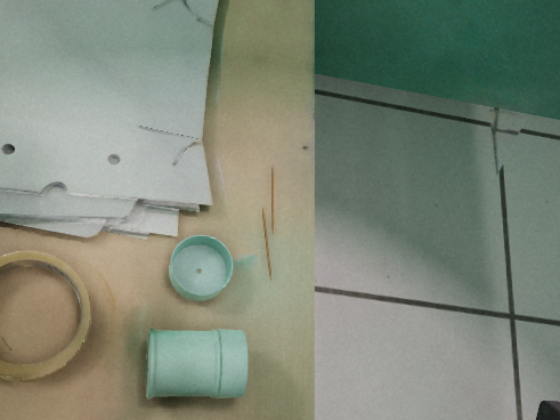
> The light turquoise holder seen at x=220, y=368 is how far from the camera?
Roughly 0.474m
> What's the z-distance of the mint green lid seen at x=200, y=288 from the camera?
Roughly 0.536m
> Could you figure out which of the clear tape roll seen at x=15, y=374 and the flat white cardboard sheet seen at x=48, y=58 is farther away?
The flat white cardboard sheet
> Less than 0.4m between the lens and pixel x=413, y=379? Reply YES or NO.
NO
> the depth at pixel x=546, y=6?
Roughly 0.834m
> Looking at this photo, what's the depth of pixel x=154, y=199?
Roughly 0.538m
> Could you work out the distance between the flat white cardboard sheet seen at x=48, y=58 and the mint green lid seen at x=200, y=288?
Roughly 0.226m
